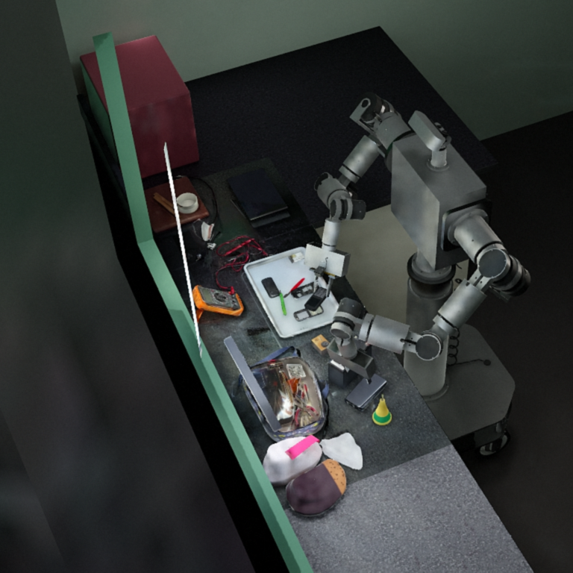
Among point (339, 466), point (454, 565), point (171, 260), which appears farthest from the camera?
point (171, 260)

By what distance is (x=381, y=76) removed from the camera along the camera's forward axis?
465.5 cm

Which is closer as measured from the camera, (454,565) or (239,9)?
(454,565)

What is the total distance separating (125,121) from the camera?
3.357m

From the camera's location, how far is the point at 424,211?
3379 millimetres

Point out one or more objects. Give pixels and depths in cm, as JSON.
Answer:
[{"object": "black rectangular slab", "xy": [249, 189], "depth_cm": 417.9}, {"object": "white tray", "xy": [265, 268], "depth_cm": 390.4}, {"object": "white cloth", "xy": [341, 452], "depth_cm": 333.0}, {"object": "dark patterned bag", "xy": [272, 430], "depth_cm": 334.0}]

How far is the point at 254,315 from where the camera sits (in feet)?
12.320

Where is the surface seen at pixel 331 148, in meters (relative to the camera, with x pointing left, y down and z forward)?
(-0.182, -0.557, 4.348)

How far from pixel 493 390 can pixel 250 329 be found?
103.0 cm

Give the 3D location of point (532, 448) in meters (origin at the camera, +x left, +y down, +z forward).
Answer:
(-0.995, 0.657, 4.373)

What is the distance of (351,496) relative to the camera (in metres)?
3.241

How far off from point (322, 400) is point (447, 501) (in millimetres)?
500

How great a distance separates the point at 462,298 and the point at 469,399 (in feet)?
3.537

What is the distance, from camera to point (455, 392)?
13.526 ft

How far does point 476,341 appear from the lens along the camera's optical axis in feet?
14.067

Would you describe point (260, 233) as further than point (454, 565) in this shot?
Yes

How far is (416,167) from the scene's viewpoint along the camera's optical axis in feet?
11.021

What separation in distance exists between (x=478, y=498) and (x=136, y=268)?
6.417ft
